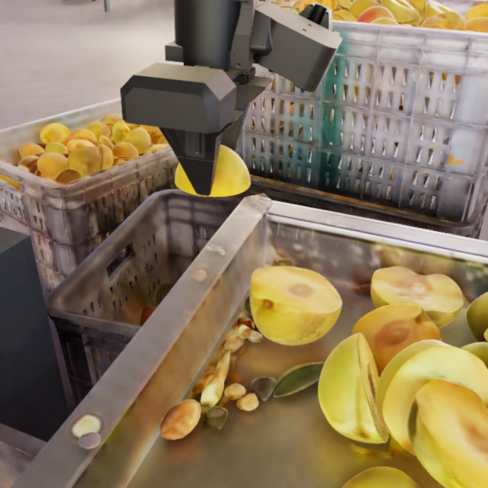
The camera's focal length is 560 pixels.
Input: Would the halved fruit at 296,297 make it through a 10 centimetres-wide passage?
Output: yes
